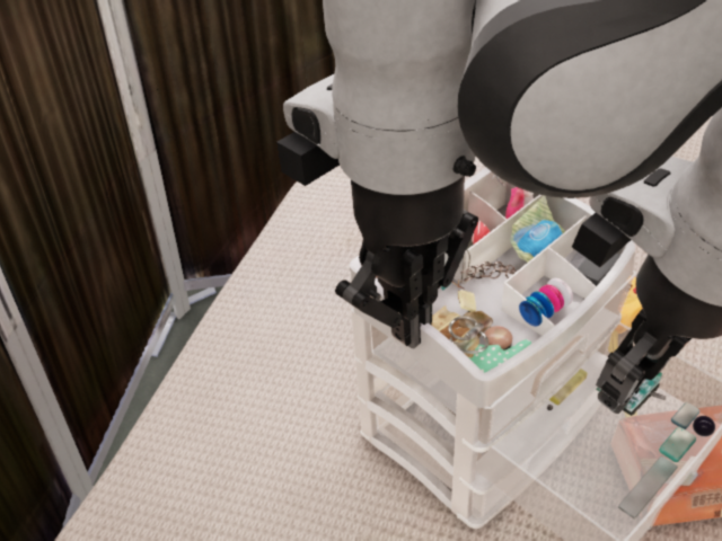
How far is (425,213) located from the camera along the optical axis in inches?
19.26

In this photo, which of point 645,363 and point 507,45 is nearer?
point 507,45

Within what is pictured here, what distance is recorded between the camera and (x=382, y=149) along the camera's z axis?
1.477 feet

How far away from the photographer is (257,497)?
76.3 cm

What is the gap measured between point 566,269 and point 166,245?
4.285 ft

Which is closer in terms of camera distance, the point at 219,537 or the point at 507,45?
the point at 507,45

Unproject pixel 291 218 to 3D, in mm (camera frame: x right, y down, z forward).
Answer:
(-96, -73, 1082)

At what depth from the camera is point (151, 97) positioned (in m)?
1.567

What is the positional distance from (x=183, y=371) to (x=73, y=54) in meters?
0.704

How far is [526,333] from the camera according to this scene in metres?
0.645

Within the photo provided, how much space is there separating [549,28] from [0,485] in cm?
117.7

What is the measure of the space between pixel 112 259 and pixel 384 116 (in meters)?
1.234

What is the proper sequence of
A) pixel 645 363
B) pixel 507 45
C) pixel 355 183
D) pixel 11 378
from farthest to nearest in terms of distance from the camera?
pixel 11 378 > pixel 645 363 > pixel 355 183 > pixel 507 45

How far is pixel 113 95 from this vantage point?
1.480 meters

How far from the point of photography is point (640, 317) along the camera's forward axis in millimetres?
585

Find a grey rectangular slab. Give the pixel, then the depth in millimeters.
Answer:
(659, 479), 664 millimeters

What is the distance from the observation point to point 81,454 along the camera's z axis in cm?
152.1

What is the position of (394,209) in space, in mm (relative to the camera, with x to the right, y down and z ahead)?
(21, -38, 487)
